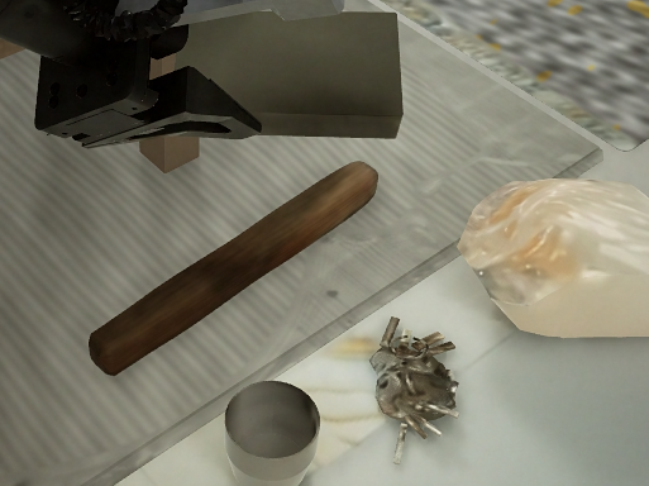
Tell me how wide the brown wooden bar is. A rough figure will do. approximately 0.04 m
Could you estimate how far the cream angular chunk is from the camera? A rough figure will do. approximately 0.82 m
